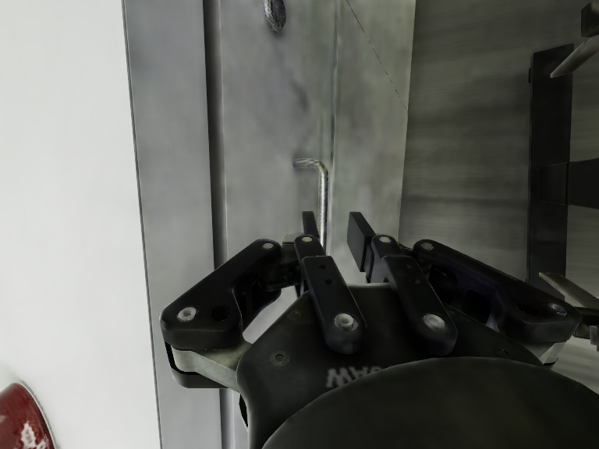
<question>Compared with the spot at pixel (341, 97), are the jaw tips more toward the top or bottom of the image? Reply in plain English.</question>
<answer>The jaw tips are closer to the bottom edge than the spot at pixel (341, 97).</answer>
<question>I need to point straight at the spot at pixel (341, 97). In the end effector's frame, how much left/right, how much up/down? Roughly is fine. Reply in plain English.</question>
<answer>The sideways and vertical offset from the gripper's axis to the spot at pixel (341, 97) is 3 centimeters right and 8 centimeters up.</answer>
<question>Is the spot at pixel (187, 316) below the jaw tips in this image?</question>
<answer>Yes.</answer>
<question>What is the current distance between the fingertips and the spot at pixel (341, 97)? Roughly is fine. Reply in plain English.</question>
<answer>From the end effector fingertips to the spot at pixel (341, 97) it is 18 centimeters.</answer>
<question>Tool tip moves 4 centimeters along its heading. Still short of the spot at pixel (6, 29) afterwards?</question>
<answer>No</answer>
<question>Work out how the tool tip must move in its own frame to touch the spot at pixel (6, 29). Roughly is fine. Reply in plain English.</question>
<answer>In the end effector's own frame, reaching the spot at pixel (6, 29) takes a move of 18 centimeters left, 11 centimeters up and 3 centimeters forward.</answer>
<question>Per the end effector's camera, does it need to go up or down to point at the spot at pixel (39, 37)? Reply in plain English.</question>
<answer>For the jaws to point directly at the spot at pixel (39, 37), the camera frame direction is up.</answer>
